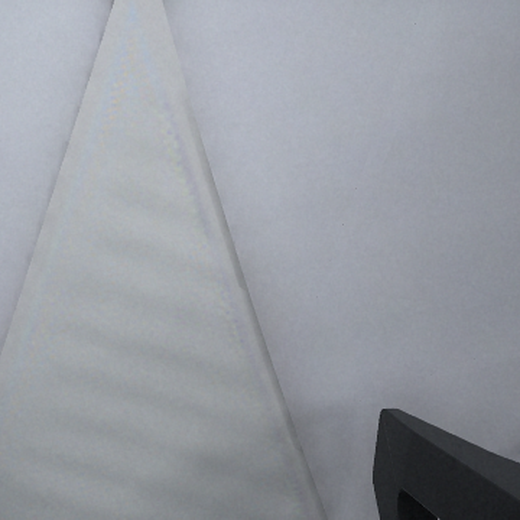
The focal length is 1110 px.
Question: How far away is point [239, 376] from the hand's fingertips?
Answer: 2.0 cm

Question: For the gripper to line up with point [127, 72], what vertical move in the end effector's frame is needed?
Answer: Up by 5.8 cm

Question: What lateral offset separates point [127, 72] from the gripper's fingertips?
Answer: Left by 0.3 cm

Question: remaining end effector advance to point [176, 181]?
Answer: 1.4 cm

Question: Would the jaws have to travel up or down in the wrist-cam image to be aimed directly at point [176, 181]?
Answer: Up

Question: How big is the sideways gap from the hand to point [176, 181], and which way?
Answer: Right by 0.5 cm

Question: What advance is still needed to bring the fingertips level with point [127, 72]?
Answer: 1.6 cm

